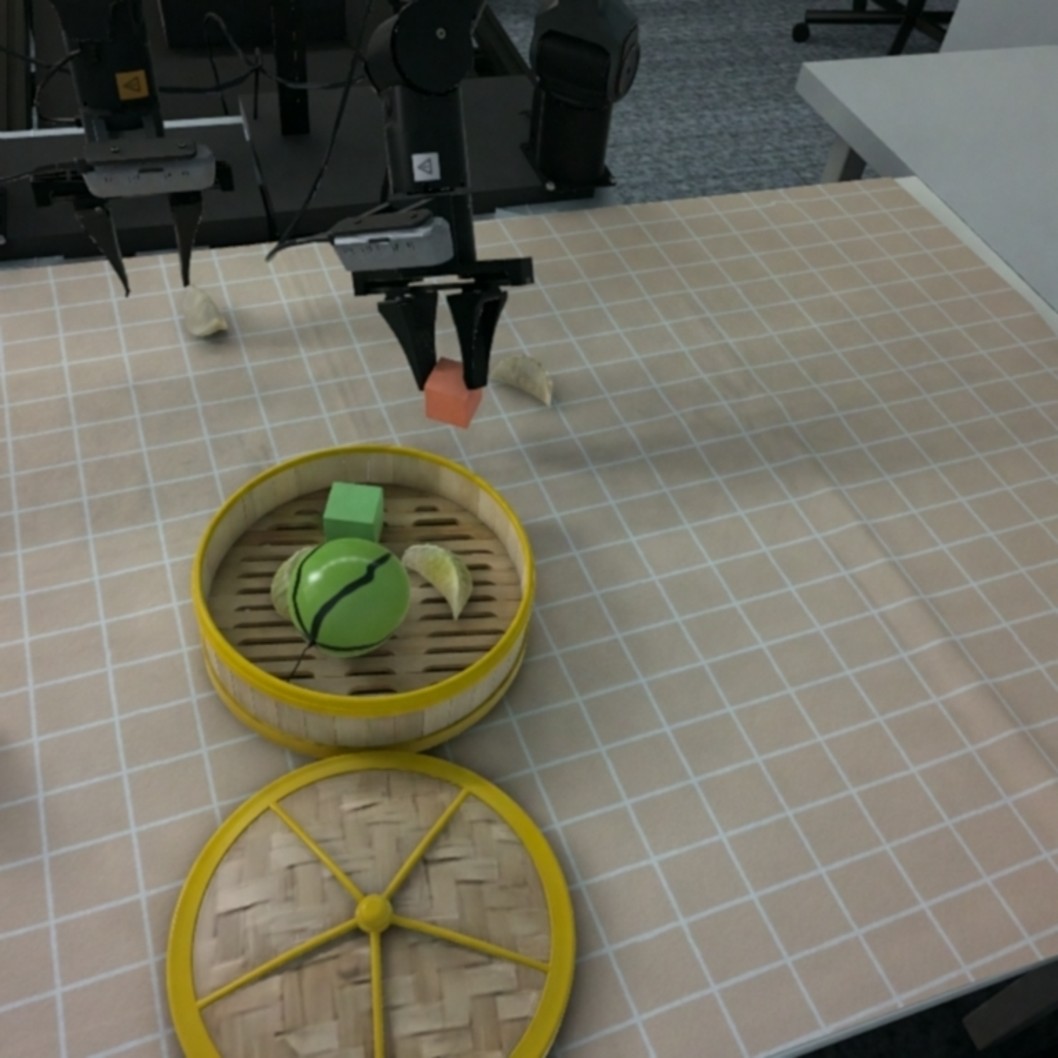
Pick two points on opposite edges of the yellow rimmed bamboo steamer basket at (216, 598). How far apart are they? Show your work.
Actual size ≈ 21.9 cm
Edges: (195, 611), (534, 589)
Apparent size = √((534 - 195)² + (611 - 589)²) = 340 px
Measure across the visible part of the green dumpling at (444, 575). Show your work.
Actual size ≈ 5.0 cm
Edges: (416, 545), (467, 599)
Apparent size = √((467 - 416)² + (599 - 545)²) = 74 px
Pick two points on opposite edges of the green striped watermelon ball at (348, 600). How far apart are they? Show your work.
Actual size ≈ 7.3 cm
Edges: (348, 656), (350, 538)
Apparent size = √((350 - 348)² + (656 - 538)²) = 118 px
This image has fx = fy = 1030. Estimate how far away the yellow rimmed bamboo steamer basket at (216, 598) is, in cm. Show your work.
Depth = focal length · actual size / apparent size = 1030 · 21.9 / 340 = 66.3 cm
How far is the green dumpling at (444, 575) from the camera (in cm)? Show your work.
Depth = focal length · actual size / apparent size = 1030 · 5.0 / 74 = 69.6 cm
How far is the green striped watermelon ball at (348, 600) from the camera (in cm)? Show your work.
Depth = focal length · actual size / apparent size = 1030 · 7.3 / 118 = 63.7 cm
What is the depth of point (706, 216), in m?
1.09
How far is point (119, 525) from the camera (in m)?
0.75
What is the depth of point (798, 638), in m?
0.73
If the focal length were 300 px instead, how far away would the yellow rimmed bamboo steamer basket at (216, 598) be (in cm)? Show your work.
Depth = focal length · actual size / apparent size = 300 · 21.9 / 340 = 19.3 cm
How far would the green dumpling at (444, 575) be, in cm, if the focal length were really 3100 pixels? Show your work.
Depth = focal length · actual size / apparent size = 3100 · 5.0 / 74 = 209.5 cm
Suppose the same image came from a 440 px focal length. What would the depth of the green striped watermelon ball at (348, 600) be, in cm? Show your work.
Depth = focal length · actual size / apparent size = 440 · 7.3 / 118 = 27.2 cm
